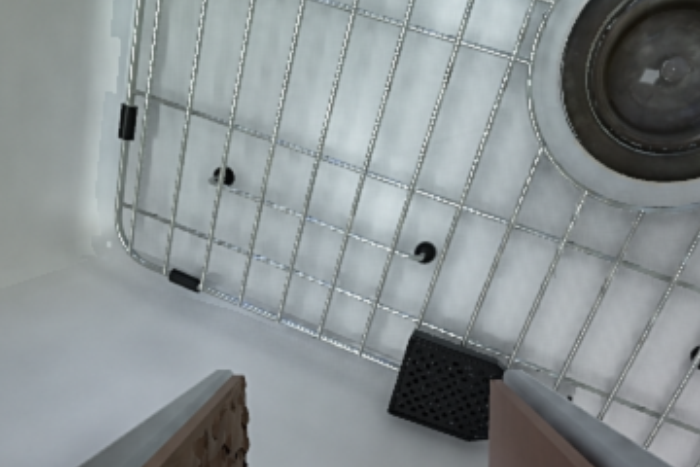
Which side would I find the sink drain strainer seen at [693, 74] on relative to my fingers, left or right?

It's right for the sink drain strainer seen at [693, 74].

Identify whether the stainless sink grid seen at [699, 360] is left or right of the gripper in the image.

Right, that's it.

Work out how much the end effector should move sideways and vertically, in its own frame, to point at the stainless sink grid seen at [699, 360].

The in-plane displacement from the gripper axis to the stainless sink grid seen at [699, 360] amounts to 0.166 meters right and 0.019 meters down.

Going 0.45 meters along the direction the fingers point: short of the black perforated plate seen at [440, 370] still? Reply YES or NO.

NO

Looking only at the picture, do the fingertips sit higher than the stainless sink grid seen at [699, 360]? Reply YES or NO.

NO.

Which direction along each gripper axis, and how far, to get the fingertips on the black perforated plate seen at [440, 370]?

The hand-frame displacement from the fingertips to the black perforated plate seen at [440, 370] is 0.043 meters right, 0.032 meters down and 0.210 meters forward.

